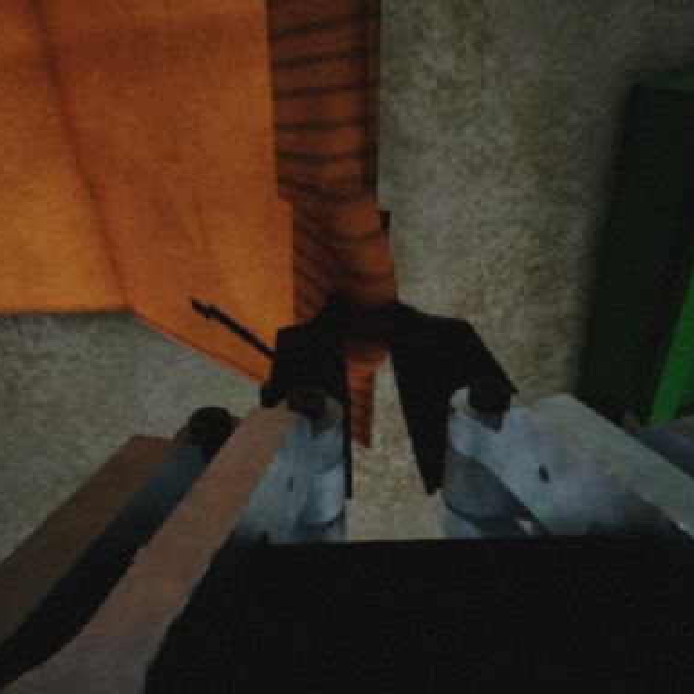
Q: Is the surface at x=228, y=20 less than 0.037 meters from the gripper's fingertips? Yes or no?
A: No.
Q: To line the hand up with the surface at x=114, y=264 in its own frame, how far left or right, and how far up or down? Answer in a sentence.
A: It's 0.111 meters to the left and 0.027 meters down.
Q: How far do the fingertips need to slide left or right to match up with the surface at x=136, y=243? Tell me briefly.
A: Roughly 0.090 meters to the left.
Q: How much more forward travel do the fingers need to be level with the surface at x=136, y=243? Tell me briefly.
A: 0.092 meters more.
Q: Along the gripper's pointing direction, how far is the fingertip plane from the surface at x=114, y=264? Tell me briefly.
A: About 0.115 meters along the axis.
